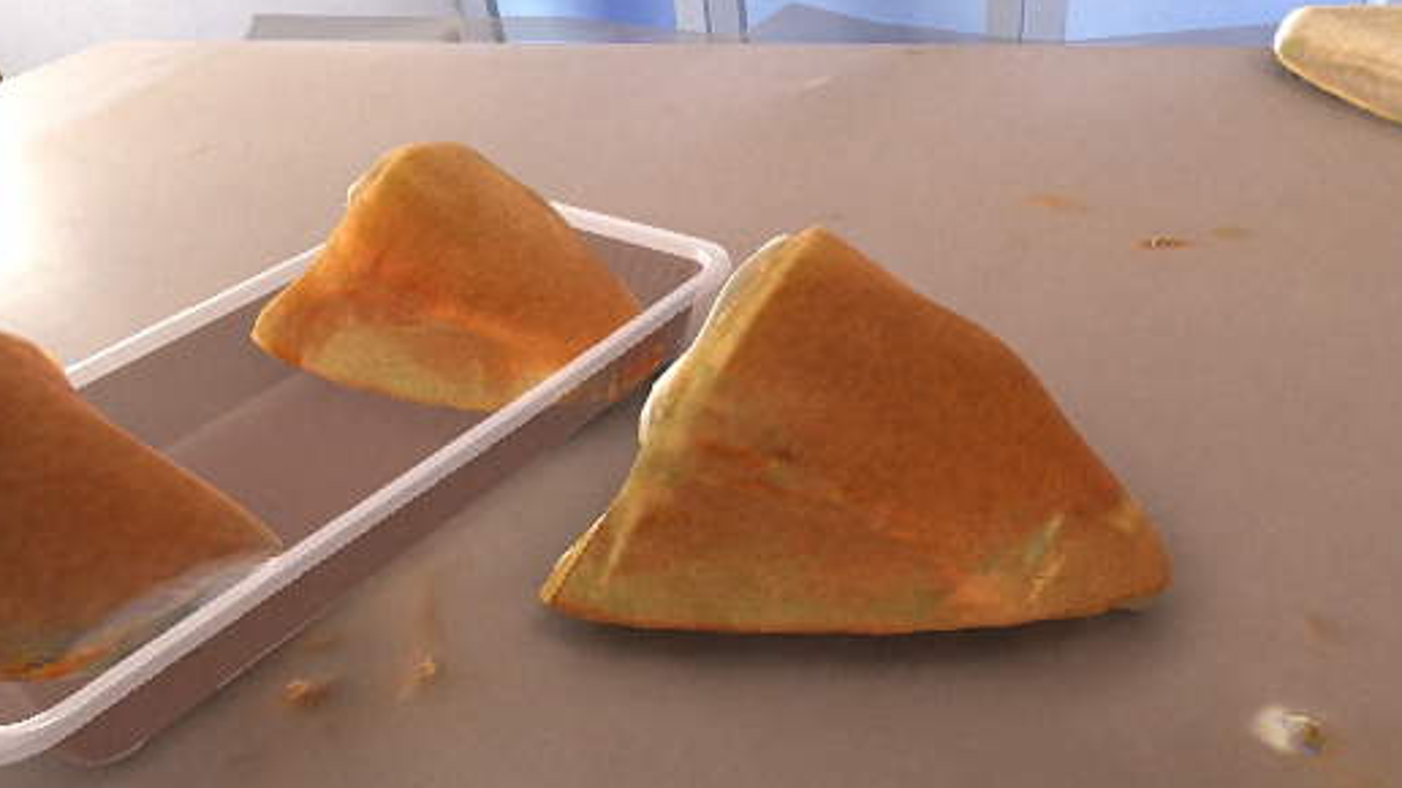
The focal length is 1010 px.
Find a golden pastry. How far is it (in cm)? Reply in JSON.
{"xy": [471, 332], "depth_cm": 26.8}
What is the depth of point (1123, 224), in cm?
33.3
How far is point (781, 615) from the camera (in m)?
0.193
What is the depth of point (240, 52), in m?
0.672
